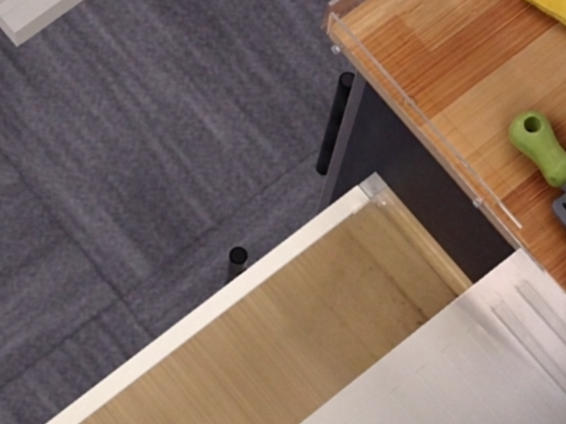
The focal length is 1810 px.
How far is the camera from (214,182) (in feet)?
5.366

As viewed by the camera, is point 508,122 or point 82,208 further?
point 82,208

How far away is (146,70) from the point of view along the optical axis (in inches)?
65.56

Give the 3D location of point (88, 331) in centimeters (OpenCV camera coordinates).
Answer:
(-17.0, 10.5, 158.4)

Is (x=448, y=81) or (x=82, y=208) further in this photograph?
(x=82, y=208)

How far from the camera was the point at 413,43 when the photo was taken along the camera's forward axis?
103.8 cm

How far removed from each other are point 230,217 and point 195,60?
0.513 feet

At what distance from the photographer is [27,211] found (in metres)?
1.614

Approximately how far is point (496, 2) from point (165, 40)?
66.9cm

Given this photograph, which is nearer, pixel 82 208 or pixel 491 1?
pixel 491 1

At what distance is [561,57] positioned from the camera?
104.2cm

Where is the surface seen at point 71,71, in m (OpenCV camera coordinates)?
(-0.194, -0.129, 1.659)

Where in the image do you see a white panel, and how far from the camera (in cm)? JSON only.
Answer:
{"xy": [331, 215], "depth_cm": 112.6}

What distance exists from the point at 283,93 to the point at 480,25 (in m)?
0.634

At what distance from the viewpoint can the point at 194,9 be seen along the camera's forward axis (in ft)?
5.537

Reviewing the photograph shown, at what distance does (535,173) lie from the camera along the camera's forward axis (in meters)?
1.018

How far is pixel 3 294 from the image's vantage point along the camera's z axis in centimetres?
158.9

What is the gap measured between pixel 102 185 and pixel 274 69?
7.66 inches
